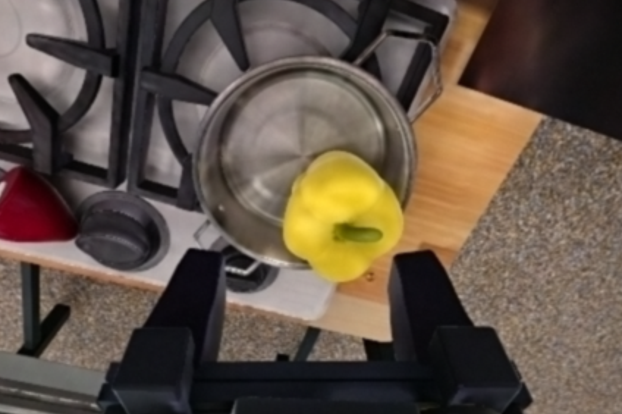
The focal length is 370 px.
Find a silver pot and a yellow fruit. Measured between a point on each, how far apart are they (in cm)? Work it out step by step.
Silver pot: at (261, 115), depth ≈ 18.1 cm
Yellow fruit: at (336, 219), depth ≈ 15.2 cm
Offset in the image plane ≈ 6.1 cm
Depth offset = 18.1 - 15.2 = 2.9 cm
Distance = √(offset in the image plane² + depth offset²) = √(6.1² + 2.9²) = 6.8 cm
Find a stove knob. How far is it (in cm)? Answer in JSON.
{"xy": [128, 248], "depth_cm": 21.9}
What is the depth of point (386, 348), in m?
0.470
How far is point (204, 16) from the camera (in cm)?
16.7
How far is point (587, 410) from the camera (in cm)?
118.0
